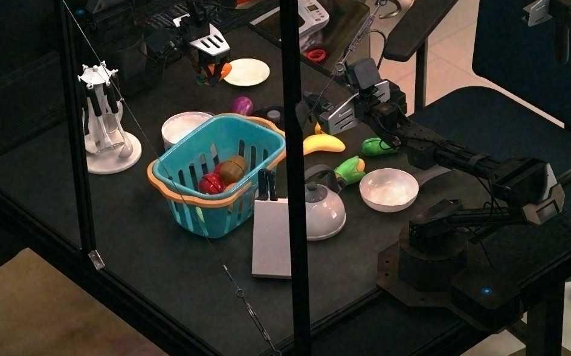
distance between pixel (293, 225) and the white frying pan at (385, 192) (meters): 0.78
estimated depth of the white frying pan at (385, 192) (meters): 4.29
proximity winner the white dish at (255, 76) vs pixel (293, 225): pixel (293, 225)
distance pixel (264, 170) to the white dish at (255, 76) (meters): 0.57
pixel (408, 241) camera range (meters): 4.02
